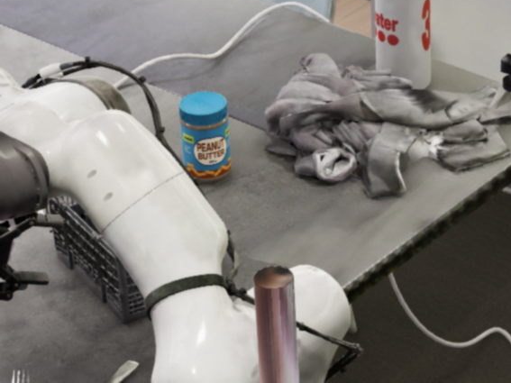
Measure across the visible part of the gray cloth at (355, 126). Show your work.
Actual span ≈ 39.1 cm
Edge pixels: (265, 111), (510, 153)
Apparent span = √((510 - 265)² + (153 - 111)²) = 249 px
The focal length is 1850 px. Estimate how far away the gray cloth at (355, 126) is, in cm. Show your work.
Depth = focal length · actual span / apparent span = 1850 · 39.1 / 249 = 290.5 cm
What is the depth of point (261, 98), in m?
3.06
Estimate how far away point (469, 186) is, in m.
2.83
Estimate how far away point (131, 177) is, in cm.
190.6
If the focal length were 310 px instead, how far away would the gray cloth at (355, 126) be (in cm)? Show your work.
Depth = focal length · actual span / apparent span = 310 · 39.1 / 249 = 48.7 cm
